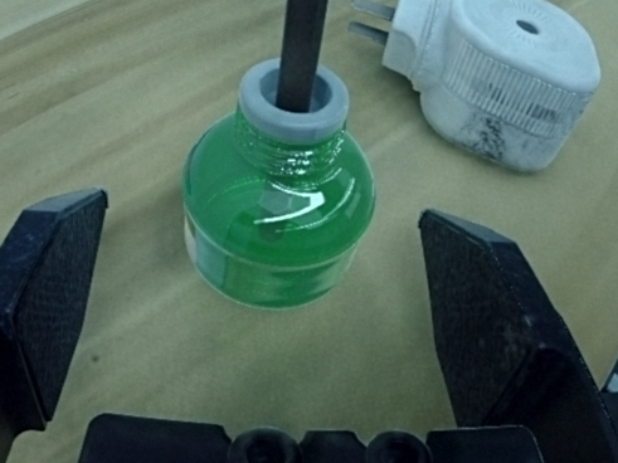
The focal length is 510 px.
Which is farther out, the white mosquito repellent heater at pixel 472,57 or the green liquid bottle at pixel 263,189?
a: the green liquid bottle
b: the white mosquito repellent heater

b

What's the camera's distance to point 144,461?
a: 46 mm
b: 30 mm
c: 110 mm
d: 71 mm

b

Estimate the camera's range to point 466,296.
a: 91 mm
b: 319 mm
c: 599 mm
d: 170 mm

a

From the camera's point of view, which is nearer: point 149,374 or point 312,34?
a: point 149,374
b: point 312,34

b

